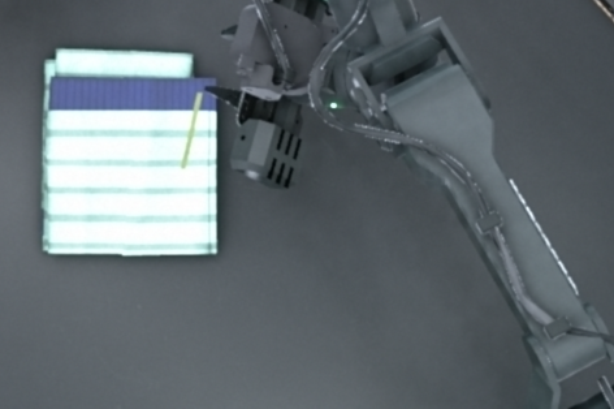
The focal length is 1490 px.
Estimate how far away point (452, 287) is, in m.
1.39
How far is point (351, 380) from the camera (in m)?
1.37
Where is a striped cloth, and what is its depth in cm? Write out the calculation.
Pixel: (160, 121)
Edge pixels: (127, 255), (132, 50)
Size in the image = sqrt((132 - 127)^2 + (255 - 50)^2) = 205 px
Physical size: about 19.0 cm
Depth = focal length * physical size / size in the image = 1490 * 19.0 / 205 = 138.1 cm
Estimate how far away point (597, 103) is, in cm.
142.1
